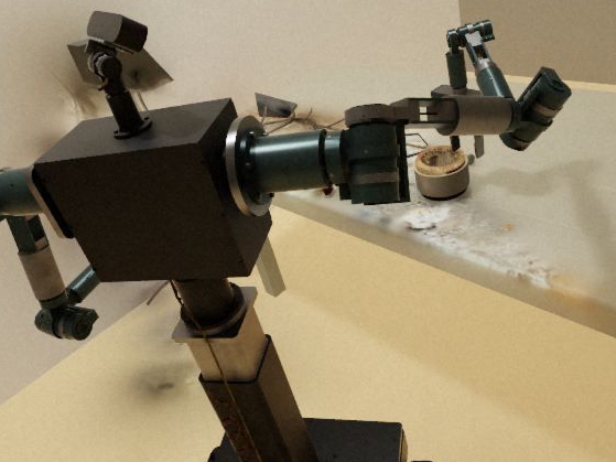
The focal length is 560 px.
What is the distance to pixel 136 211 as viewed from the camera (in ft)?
3.07

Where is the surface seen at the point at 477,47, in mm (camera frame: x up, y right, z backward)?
(396, 367, -1219)

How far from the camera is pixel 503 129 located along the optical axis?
96.3cm

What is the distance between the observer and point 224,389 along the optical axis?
47.86 inches

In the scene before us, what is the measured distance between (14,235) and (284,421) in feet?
2.41

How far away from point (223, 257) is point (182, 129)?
0.23 m

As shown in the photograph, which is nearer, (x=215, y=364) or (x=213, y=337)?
(x=213, y=337)

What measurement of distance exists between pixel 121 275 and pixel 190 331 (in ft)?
0.62

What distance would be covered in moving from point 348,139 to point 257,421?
2.365 feet

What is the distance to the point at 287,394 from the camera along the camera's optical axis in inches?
53.10

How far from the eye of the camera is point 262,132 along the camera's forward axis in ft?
3.09

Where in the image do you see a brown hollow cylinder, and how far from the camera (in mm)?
(444, 181), 1462 mm

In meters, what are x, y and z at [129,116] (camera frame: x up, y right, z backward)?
(0.187, -0.291, -0.903)

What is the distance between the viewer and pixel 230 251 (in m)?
0.95

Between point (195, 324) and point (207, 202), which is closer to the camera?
point (207, 202)

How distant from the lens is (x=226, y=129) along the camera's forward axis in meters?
0.92

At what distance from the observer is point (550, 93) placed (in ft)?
3.12

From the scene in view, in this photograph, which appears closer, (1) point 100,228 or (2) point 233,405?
(1) point 100,228
